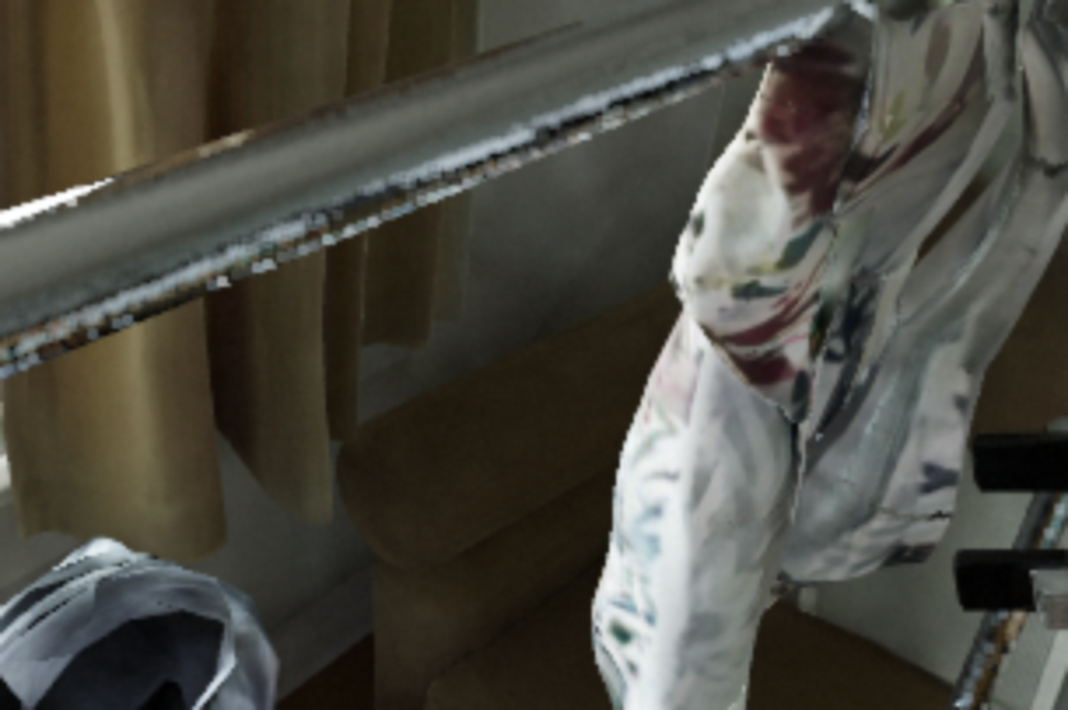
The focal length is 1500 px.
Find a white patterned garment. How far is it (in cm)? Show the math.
Position in the image: (880, 393)
Edges: (679, 315), (969, 428)
Size in the image = sqrt((969 - 679)^2 + (428 - 315)^2) = 311 px
Real size: about 10.1 cm
Depth = focal length * real size / size in the image = 1500 * 10.1 / 311 = 48.7 cm
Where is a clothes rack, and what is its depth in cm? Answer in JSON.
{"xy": [33, 271], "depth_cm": 21.6}
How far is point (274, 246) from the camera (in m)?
0.248
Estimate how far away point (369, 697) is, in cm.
230.7
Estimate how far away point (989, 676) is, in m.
0.967
